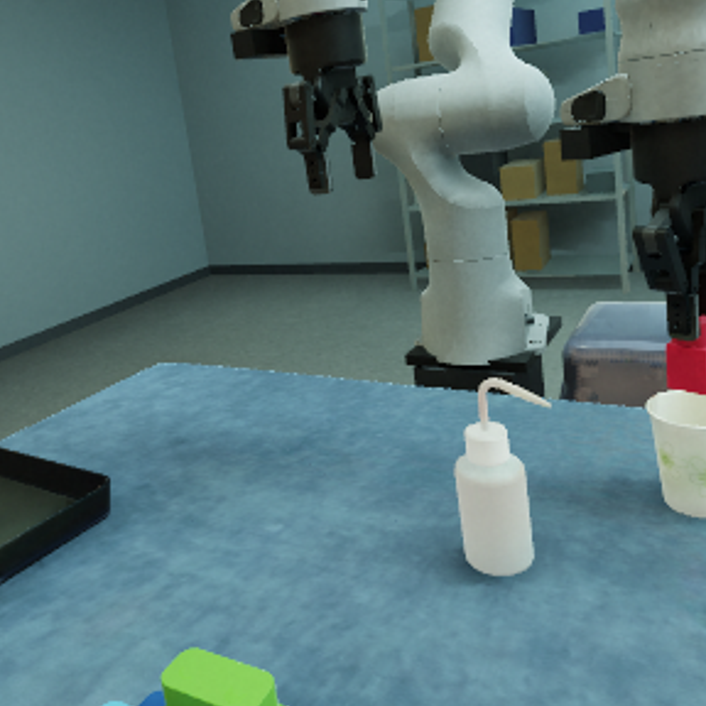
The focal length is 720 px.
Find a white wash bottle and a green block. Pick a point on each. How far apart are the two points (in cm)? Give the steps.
White wash bottle: pixel (496, 493), depth ≈ 54.0 cm
Green block: pixel (214, 682), depth ≈ 36.2 cm
Gap across the image ≈ 19.7 cm
Depth gap = 54.0 - 36.2 = 17.8 cm
Straight-line distance = √(gap across the image² + depth gap²) = √(19.7² + 17.8²) = 26.6 cm
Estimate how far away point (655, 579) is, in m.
0.526
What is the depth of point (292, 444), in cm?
83.1
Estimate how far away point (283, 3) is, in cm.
66.3
